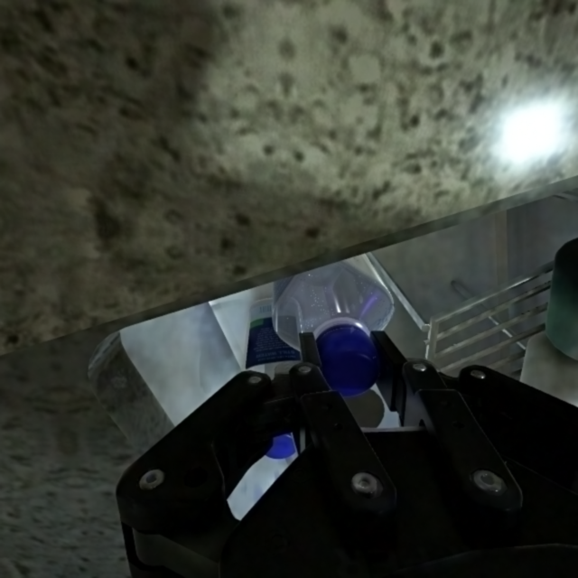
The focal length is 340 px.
What's the range from the camera to the wire rack at pixel (512, 283) (mm)? Answer: 190 mm
Measure the wire rack at pixel (512, 283) to the spot at pixel (237, 550), straight line. I need it in mm. Answer: 193 mm
For this image, determine the depth of the spot at pixel (237, 550). I need it in mm. Answer: 64 mm
Estimate the camera's range to the spot at pixel (59, 137). I need it in mm. Answer: 117 mm
i need the depth for the spot at pixel (351, 378)
I need it in mm. Answer: 152 mm
What is the depth value of the spot at pixel (53, 450) (mm)? Answer: 184 mm
please estimate depth for the spot at pixel (395, 110)
I need it in mm. Answer: 118 mm
What's the camera depth reading for the spot at pixel (339, 557) (mm)? Answer: 62 mm
